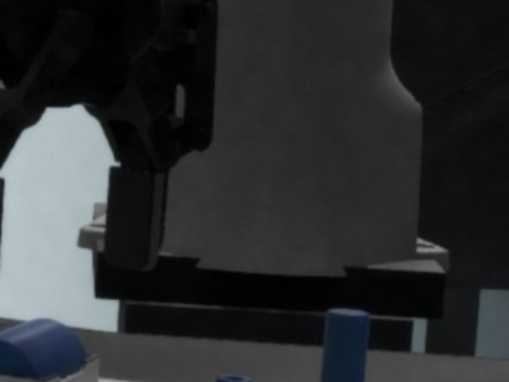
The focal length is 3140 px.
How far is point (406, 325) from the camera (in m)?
1.529
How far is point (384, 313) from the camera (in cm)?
153.7
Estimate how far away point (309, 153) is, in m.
1.525
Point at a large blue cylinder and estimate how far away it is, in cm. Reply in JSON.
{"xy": [8, 354], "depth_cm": 113.2}
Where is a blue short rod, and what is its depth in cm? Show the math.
Location: (337, 354)
Endpoints: (322, 365), (364, 369)
Size in the image = sqrt((364 - 322)^2 + (369 - 365)^2) = 42 px
Physical size: about 1.5 cm
Depth = focal length * physical size / size in the image = 3140 * 1.5 / 42 = 112.1 cm
